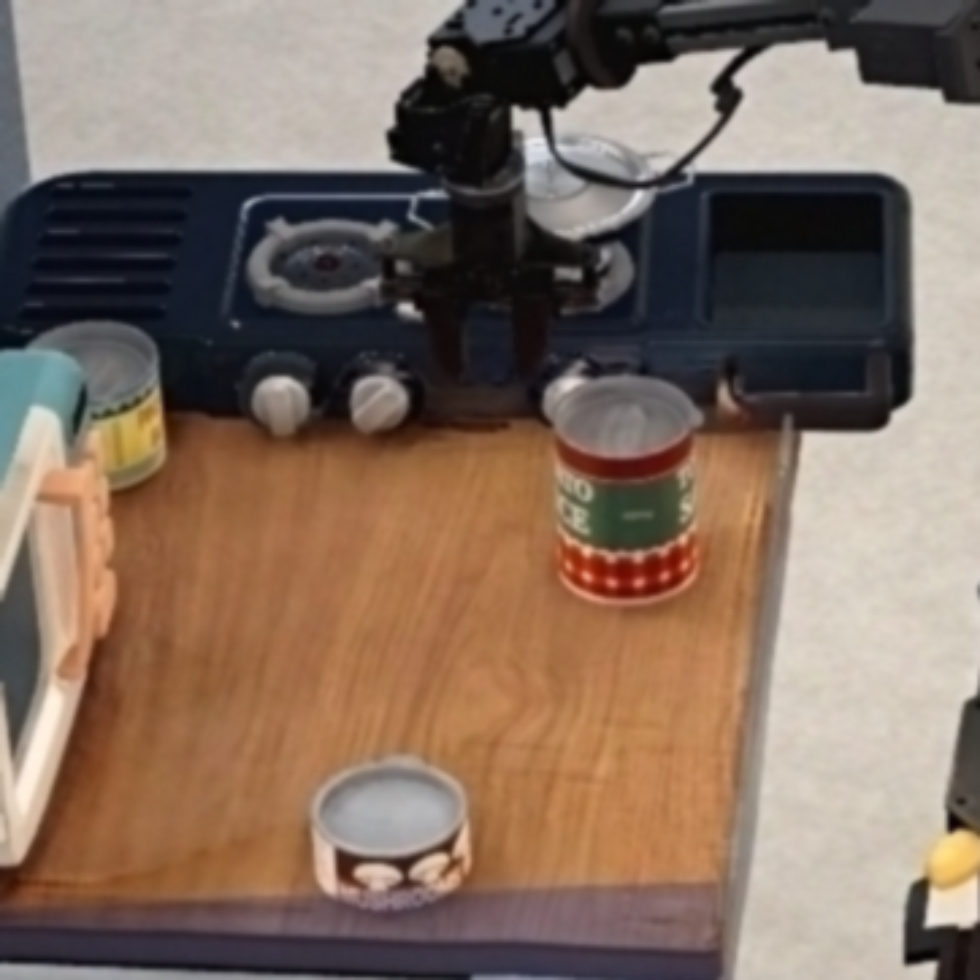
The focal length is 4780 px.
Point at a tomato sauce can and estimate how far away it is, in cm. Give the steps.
Position in the image: (605, 529)
Edges: (557, 516), (695, 513)
Size in the image = √((695 − 557)² + (516 − 513)²) = 138 px
Actual size ≈ 6.3 cm
Distance = focal length × actual size ÷ size in the image = 4780 × 6.3 ÷ 138 = 218.2 cm
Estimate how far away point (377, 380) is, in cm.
230.4
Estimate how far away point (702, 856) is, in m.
2.06
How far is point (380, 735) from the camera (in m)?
2.13
